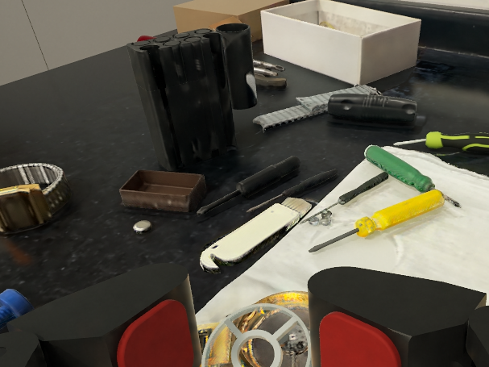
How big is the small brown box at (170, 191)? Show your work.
True size ~ 5.5 cm
Opposite edges: (121, 187), (204, 194)
Size in pixels = sqrt((204 - 121)**2 + (194 - 187)**2) = 83 px
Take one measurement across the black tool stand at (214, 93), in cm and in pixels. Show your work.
True size ~ 8.6 cm
Opposite edges: (143, 108), (255, 85)
Size in pixels = sqrt((255 - 143)**2 + (108 - 85)**2) = 114 px
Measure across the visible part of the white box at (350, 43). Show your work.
True size ~ 18.9 cm
Opposite edges: (261, 25), (417, 58)
Size in pixels = sqrt((417 - 261)**2 + (58 - 25)**2) = 159 px
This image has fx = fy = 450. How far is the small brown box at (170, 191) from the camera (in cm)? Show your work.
Distance = focal length * true size / size in pixels = 450 * 5.5 / 83 = 29.8 cm
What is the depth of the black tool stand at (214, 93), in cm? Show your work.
Distance = focal length * true size / size in pixels = 450 * 8.6 / 114 = 33.9 cm
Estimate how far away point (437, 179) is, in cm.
31.6
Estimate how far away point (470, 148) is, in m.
0.343
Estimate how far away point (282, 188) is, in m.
0.318
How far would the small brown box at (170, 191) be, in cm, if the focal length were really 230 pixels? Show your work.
Distance = focal length * true size / size in pixels = 230 * 5.5 / 83 = 15.2 cm
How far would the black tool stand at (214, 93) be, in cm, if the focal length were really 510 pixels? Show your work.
Distance = focal length * true size / size in pixels = 510 * 8.6 / 114 = 38.5 cm
